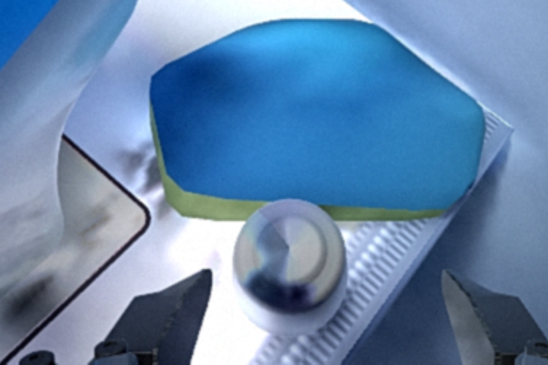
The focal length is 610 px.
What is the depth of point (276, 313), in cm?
24.5
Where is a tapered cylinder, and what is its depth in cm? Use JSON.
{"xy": [285, 290], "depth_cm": 23.6}
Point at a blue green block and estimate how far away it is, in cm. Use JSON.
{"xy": [263, 137], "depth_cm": 31.5}
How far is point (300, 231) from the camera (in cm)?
23.9
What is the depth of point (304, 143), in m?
0.32
